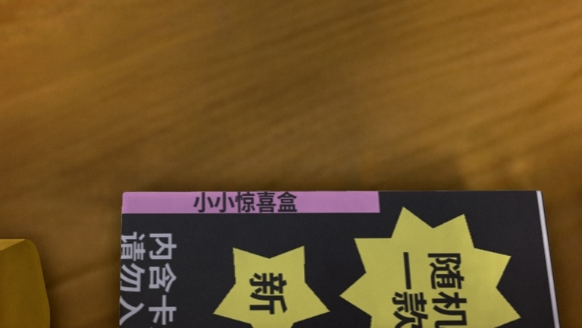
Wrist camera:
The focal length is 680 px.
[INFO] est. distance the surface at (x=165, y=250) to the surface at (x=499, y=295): 4 centimeters
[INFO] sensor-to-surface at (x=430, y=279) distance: 8 centimeters
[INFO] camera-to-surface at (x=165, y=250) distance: 8 centimeters
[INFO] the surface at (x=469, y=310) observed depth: 7 centimeters
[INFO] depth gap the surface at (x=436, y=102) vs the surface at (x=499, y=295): 3 centimeters
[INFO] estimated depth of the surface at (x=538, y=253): 8 centimeters
